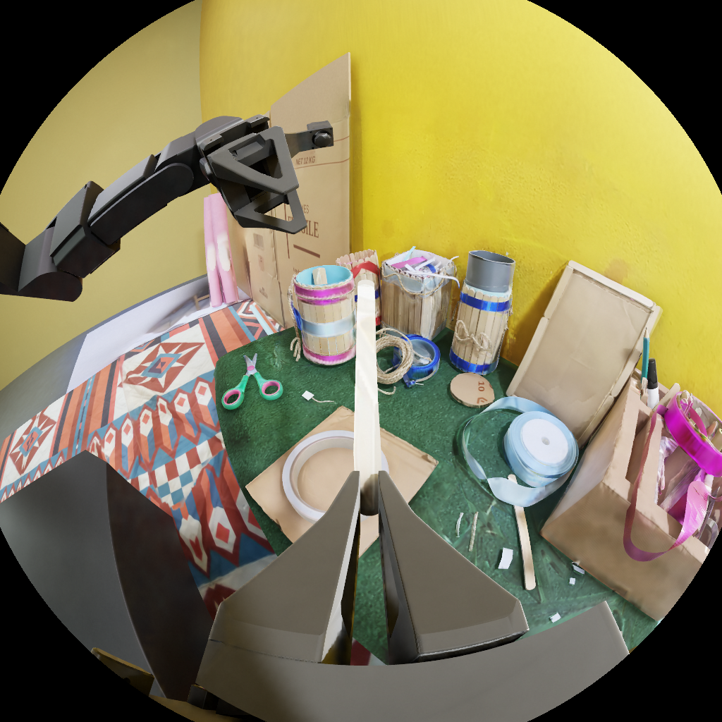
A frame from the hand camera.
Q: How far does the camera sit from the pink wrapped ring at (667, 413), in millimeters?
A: approximately 142 millimeters
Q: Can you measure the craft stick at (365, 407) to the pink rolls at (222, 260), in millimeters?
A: approximately 1334 millimeters
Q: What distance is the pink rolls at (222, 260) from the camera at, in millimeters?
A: approximately 1151 millimeters
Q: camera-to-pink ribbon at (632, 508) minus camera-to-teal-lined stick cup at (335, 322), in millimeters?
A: approximately -245 millimeters
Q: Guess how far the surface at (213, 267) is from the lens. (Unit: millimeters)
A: approximately 1155 millimeters
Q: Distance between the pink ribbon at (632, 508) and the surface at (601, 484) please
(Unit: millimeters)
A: approximately 32 millimeters
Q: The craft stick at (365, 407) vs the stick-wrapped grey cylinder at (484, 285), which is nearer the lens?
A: the craft stick
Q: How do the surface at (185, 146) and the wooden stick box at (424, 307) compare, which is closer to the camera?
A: the surface at (185, 146)
